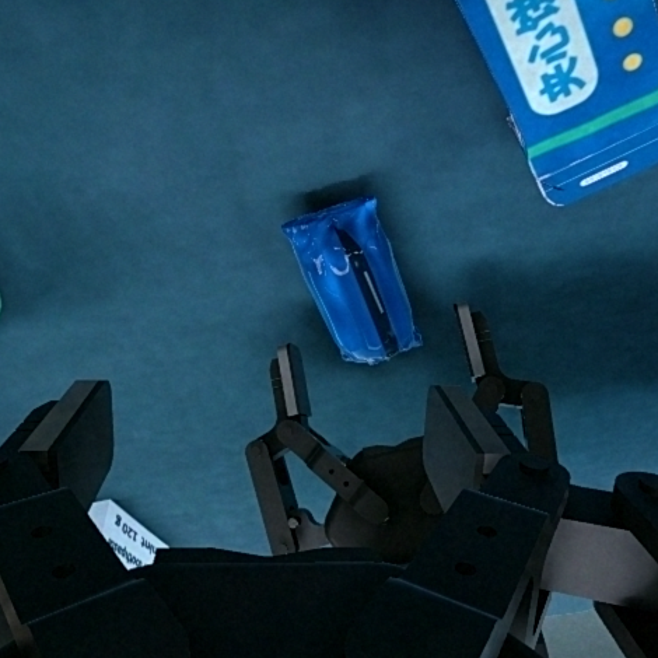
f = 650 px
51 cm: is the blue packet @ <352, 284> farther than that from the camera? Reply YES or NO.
NO
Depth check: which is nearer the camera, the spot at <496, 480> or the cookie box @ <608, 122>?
The spot at <496, 480> is in front.
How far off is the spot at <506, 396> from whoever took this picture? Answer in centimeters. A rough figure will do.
Depth: 30 cm.
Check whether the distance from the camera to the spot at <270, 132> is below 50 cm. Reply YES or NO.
YES
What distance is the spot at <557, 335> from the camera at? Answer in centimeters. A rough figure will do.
38 cm or so.
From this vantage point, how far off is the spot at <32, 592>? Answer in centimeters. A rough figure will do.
That's 7 cm.
